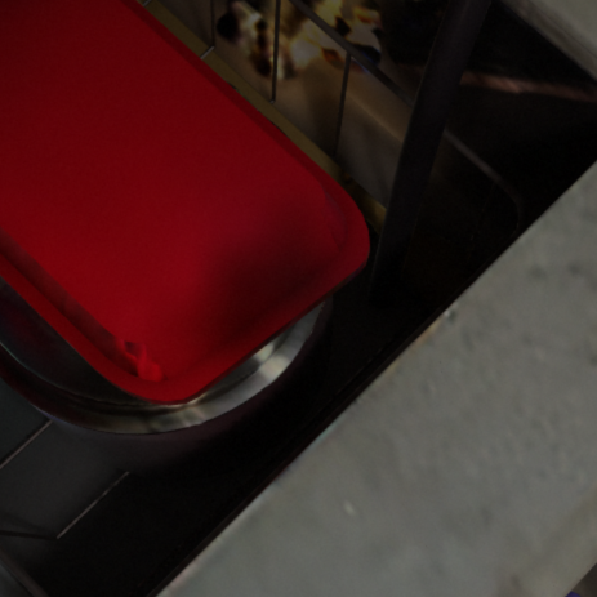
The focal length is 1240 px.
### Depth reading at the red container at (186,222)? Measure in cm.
49.8

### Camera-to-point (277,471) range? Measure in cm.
61.9

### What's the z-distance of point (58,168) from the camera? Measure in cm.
50.7

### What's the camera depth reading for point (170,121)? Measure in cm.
51.2

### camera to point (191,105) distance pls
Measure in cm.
51.4

